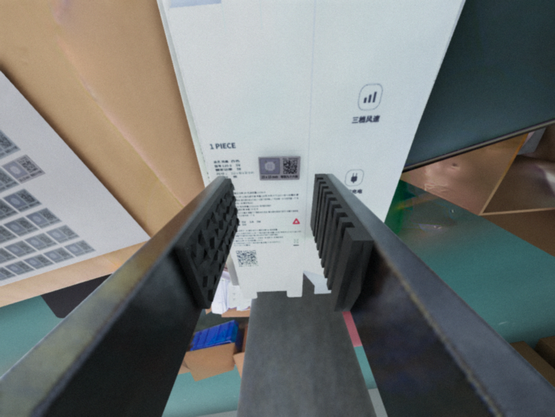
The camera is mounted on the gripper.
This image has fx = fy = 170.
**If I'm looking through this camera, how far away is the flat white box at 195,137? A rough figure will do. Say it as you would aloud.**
eleven centimetres

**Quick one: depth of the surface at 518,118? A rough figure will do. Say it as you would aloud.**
twelve centimetres

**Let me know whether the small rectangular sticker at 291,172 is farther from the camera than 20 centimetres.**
no

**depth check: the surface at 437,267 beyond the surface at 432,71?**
yes

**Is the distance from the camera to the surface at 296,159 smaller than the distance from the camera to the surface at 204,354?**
yes

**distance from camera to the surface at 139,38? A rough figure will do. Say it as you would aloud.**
nine centimetres

